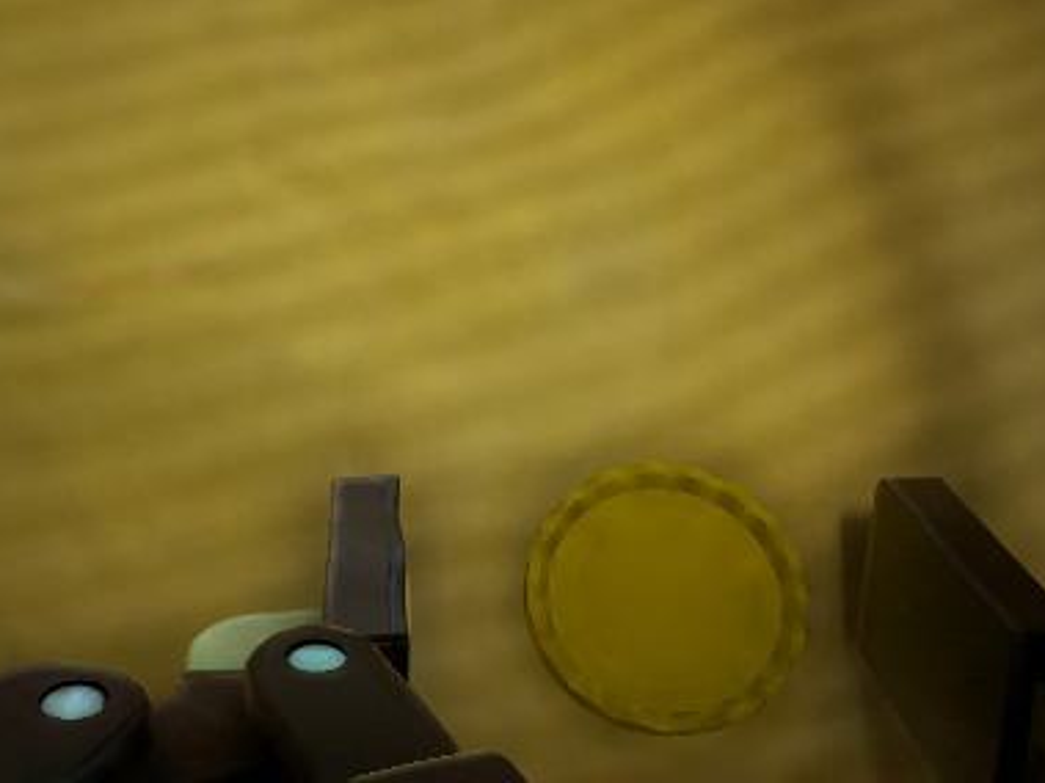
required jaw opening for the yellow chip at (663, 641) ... 3.2 centimetres
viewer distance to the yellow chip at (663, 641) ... 17.0 centimetres
